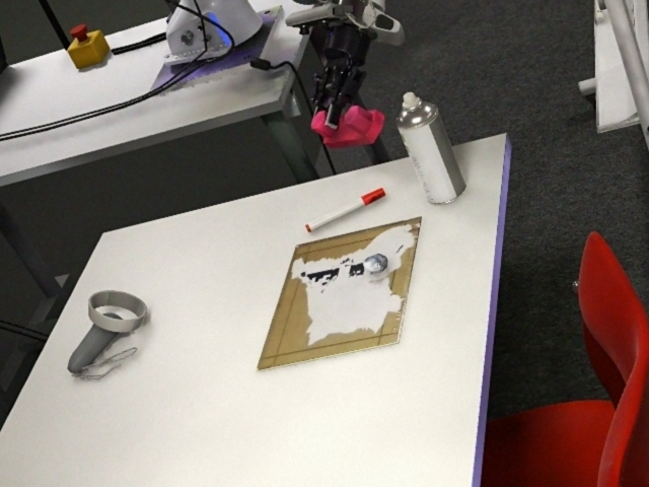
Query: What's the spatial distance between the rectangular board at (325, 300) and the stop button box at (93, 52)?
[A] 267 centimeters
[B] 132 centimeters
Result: B
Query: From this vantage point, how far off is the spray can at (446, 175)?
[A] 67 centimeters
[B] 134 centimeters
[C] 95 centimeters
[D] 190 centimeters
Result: D
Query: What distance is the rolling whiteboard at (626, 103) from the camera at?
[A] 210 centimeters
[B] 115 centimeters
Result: A
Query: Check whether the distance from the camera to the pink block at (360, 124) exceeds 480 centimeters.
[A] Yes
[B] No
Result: B
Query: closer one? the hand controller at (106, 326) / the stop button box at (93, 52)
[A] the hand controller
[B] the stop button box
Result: A
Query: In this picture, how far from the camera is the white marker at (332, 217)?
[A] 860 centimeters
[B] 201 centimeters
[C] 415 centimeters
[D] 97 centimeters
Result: B
